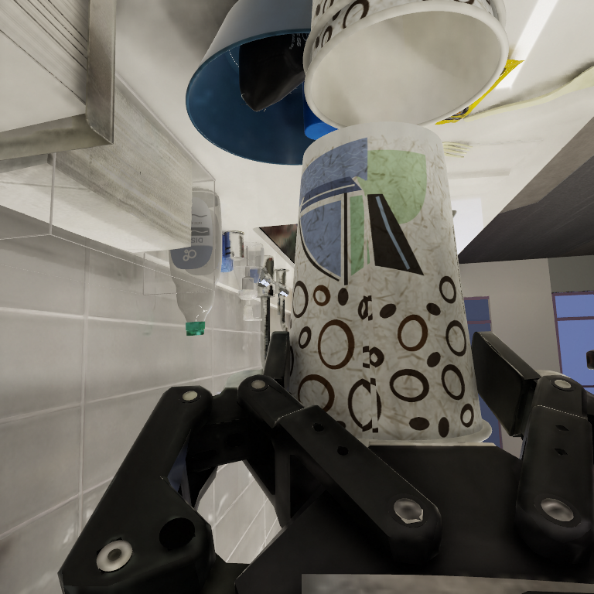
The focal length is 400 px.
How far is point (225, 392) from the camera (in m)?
0.123
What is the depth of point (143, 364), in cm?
61.5
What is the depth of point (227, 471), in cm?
93.7
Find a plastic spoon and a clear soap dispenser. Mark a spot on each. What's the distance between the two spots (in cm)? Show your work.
Plastic spoon: at (587, 76), depth ≈ 38.4 cm
Clear soap dispenser: at (248, 275), depth ≈ 93.5 cm
Offset across the image ≈ 42.0 cm
Depth offset = 93.5 − 38.4 = 55.1 cm
Distance = √(offset across the image² + depth offset²) = √(42.0² + 55.1²) = 69.3 cm
